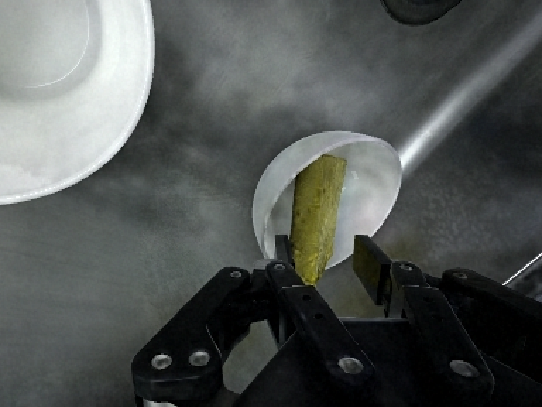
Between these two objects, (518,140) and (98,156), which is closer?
(98,156)

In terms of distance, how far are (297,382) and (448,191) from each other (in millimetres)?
229

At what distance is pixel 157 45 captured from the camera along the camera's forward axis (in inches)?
5.64

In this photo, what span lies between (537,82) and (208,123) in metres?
0.25

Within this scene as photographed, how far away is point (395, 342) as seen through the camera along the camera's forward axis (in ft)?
0.28

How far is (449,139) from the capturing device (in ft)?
0.86

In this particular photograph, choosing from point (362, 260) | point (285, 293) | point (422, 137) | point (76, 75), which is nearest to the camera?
point (285, 293)

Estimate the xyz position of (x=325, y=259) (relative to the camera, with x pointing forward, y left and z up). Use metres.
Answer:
(0.230, -0.041, -0.043)

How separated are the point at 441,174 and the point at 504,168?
4.0 cm

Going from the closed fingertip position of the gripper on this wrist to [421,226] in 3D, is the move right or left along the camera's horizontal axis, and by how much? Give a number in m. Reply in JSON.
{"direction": "right", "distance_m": 0.095}

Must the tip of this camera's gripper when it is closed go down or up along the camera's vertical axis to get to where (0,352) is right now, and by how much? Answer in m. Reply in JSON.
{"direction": "down", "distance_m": 0.017}

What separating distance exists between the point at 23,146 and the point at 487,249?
10.72 inches

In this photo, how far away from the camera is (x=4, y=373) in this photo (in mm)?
76

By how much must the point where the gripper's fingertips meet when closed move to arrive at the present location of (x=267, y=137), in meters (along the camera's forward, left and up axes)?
(0.035, 0.031, 0.074)

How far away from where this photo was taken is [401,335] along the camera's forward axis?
9.0cm

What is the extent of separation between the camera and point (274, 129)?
0.21 meters

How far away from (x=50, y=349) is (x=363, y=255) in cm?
13.8

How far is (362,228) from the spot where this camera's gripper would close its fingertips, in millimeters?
97

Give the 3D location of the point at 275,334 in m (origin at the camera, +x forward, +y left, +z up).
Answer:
(0.117, -0.001, -0.052)

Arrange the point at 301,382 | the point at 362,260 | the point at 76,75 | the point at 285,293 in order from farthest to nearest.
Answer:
the point at 362,260 > the point at 76,75 > the point at 285,293 > the point at 301,382

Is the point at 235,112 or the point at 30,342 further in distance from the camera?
the point at 235,112

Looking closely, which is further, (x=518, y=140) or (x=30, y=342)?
(x=518, y=140)

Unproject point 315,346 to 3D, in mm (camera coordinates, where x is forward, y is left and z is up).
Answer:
(77, -11, -37)

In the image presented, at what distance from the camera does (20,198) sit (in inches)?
2.65

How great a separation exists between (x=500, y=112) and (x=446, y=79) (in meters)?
0.05

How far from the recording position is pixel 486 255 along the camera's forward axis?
0.720 feet

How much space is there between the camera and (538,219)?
0.691ft
